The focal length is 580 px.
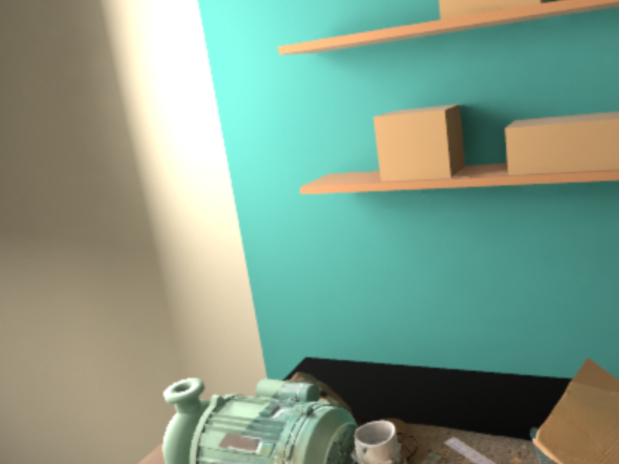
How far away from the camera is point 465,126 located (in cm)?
164.0

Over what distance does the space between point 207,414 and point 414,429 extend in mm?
461

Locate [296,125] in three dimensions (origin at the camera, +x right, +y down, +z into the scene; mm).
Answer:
(-39, -347, 1892)

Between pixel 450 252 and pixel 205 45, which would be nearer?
pixel 450 252

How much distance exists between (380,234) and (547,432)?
1015 millimetres

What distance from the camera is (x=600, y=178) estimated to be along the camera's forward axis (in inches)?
52.34

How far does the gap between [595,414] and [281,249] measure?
4.148 ft

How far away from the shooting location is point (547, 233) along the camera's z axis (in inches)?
63.69

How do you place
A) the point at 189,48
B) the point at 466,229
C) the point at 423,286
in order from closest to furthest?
the point at 466,229 < the point at 423,286 < the point at 189,48

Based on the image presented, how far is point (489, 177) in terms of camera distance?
1.458 m

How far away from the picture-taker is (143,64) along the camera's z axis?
2.102m

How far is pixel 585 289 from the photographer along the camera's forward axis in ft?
5.288

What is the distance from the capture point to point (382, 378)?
1901 millimetres

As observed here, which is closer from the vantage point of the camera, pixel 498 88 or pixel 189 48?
pixel 498 88

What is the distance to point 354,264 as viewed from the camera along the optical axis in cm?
194.2

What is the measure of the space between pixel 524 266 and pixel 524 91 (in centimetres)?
50.8

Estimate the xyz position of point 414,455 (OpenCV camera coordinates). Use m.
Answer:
(0.218, 0.459, 1.184)

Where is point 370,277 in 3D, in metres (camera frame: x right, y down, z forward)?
(0.206, 0.152, 1.928)

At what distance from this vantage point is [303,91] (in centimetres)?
184.5

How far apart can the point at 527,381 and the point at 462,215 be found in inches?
21.58

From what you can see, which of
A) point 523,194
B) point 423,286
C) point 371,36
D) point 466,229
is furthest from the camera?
point 423,286

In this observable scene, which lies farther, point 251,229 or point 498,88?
point 251,229

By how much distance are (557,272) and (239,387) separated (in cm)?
131.5
